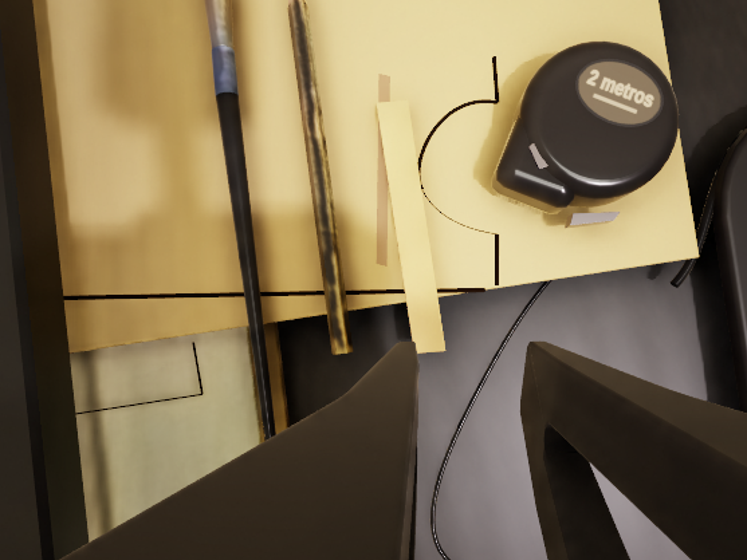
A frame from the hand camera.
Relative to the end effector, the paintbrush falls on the left.
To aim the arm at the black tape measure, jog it 0.052 m to the right and 0.026 m up.
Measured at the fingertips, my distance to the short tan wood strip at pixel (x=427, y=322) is 0.092 m.
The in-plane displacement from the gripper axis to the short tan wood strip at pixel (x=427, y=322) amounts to 0.002 m to the left and 0.037 m down.
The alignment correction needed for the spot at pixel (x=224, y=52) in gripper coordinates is 0.071 m to the left and 0.045 m up.
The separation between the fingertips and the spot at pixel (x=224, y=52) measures 0.151 m.
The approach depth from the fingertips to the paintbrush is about 0.128 m.
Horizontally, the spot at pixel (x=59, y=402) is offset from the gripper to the left.
